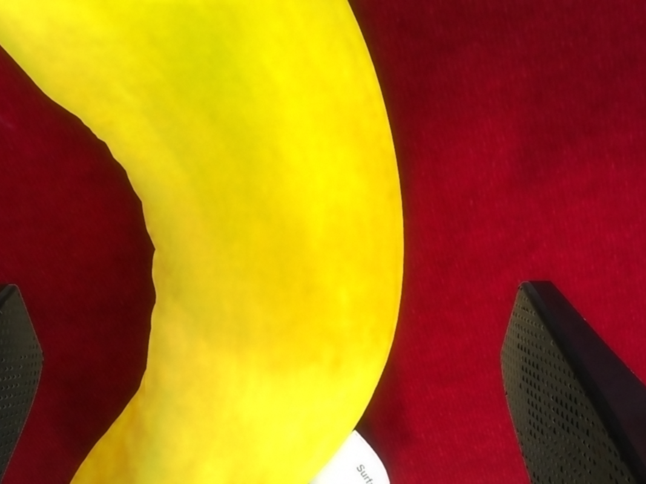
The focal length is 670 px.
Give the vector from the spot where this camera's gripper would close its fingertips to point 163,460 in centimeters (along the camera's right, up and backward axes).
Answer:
(-2.3, -3.1, -0.9)

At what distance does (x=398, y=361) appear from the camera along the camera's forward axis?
178mm

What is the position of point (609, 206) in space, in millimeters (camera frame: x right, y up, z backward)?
(67, 8, -158)

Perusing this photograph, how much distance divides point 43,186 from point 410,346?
3.91 inches

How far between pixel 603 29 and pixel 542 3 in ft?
0.047

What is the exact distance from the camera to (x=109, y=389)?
18.2cm

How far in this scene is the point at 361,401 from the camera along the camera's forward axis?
133 mm

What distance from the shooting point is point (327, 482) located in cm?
16.4

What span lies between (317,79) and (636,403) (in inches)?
2.55

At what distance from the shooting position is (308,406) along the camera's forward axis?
0.123 meters

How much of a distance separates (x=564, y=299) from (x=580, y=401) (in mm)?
22

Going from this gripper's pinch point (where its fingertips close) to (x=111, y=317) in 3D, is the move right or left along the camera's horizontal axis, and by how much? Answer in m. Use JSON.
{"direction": "left", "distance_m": 0.044}

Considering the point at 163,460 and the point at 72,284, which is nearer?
the point at 163,460

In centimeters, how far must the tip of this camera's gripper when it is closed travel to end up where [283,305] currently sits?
1.8

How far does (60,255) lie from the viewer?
0.533 feet

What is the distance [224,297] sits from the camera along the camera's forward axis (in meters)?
0.111

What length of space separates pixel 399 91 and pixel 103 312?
92mm

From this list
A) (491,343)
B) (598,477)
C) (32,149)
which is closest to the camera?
(598,477)

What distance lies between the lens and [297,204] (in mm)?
103

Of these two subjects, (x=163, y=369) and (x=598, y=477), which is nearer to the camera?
(x=598, y=477)

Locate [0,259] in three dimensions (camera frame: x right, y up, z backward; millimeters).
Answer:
(-79, -4, -163)

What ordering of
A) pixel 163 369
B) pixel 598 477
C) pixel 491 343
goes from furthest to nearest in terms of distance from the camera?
pixel 491 343, pixel 163 369, pixel 598 477

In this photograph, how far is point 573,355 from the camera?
10.2 cm

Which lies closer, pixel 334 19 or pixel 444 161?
pixel 334 19

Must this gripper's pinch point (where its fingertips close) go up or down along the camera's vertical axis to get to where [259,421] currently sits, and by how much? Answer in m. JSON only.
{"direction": "down", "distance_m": 0.019}

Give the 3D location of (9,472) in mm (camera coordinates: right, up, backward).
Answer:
(-93, -68, -196)
